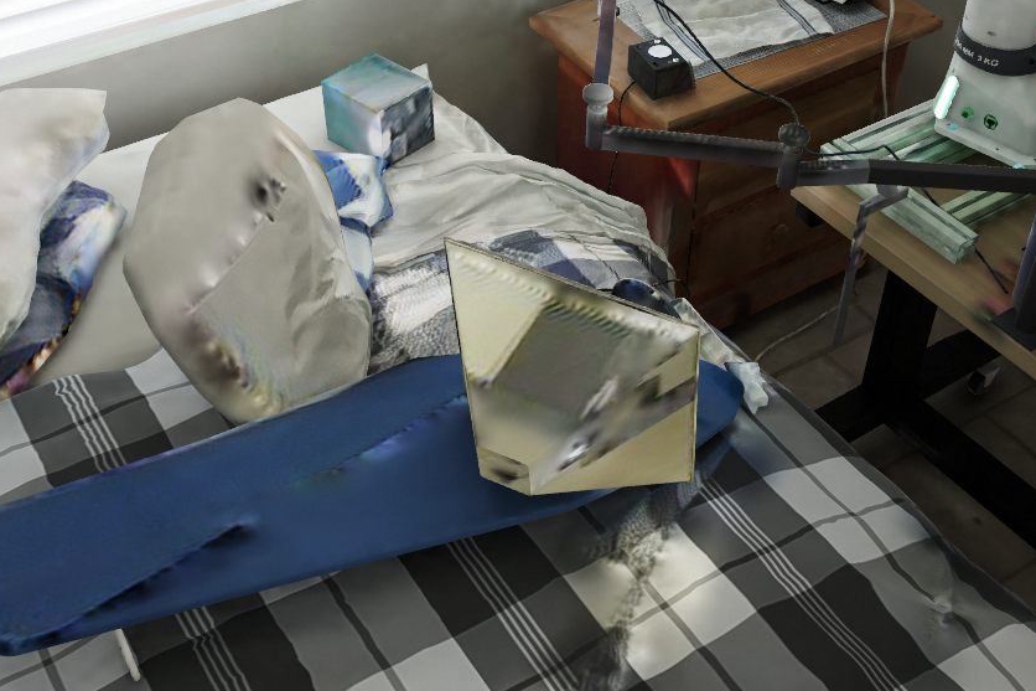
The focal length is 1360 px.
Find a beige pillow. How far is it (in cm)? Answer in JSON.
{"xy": [257, 192], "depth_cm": 163.1}
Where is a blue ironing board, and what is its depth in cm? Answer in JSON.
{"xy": [320, 472], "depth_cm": 152.8}
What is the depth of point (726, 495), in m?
1.619
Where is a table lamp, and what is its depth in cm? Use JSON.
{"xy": [526, 341], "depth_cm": 141.5}
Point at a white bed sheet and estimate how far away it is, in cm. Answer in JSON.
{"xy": [517, 192], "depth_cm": 202.7}
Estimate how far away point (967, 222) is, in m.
1.903
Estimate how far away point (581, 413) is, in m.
1.380
